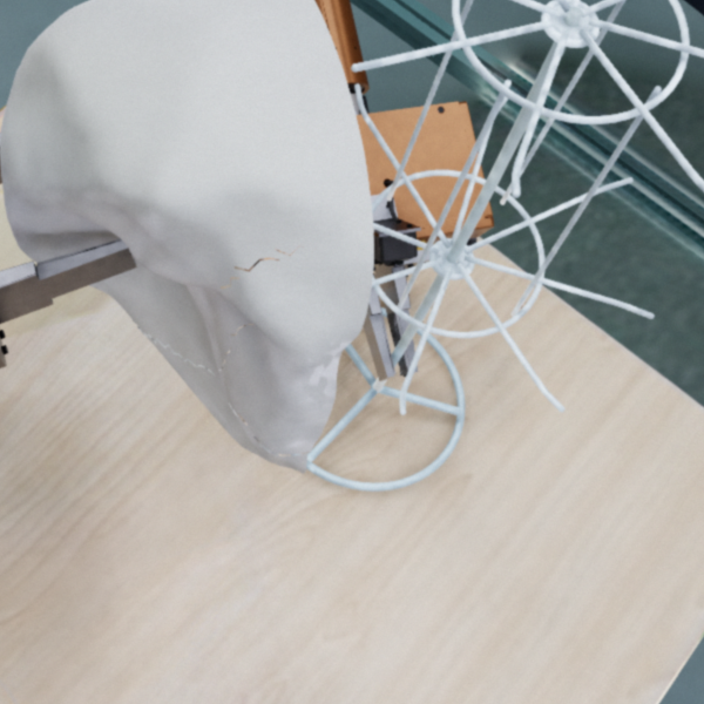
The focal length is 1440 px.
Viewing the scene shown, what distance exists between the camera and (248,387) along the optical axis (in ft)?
1.943

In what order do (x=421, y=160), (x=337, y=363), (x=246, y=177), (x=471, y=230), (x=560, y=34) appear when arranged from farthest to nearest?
(x=421, y=160) → (x=471, y=230) → (x=560, y=34) → (x=337, y=363) → (x=246, y=177)

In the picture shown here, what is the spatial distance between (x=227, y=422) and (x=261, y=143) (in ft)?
0.688

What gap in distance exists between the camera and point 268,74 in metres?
0.533

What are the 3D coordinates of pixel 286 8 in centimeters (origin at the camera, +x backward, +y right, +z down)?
(-55.1, -2.5, -12.9)

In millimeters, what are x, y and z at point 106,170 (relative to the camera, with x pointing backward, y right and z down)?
(-532, -91, -67)

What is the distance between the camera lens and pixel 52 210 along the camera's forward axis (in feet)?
1.928

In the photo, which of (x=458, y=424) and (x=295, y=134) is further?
(x=458, y=424)

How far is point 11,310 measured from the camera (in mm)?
615

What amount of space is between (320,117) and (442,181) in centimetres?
39.2

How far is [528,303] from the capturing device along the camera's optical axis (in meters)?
0.788

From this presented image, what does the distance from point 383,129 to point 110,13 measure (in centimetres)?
35.7

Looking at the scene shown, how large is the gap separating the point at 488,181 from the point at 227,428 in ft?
0.591

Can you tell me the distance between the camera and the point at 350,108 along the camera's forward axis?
1.736 feet

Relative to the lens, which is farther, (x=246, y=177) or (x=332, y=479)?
(x=332, y=479)

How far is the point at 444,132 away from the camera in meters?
0.918

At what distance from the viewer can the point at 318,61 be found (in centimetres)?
53.7
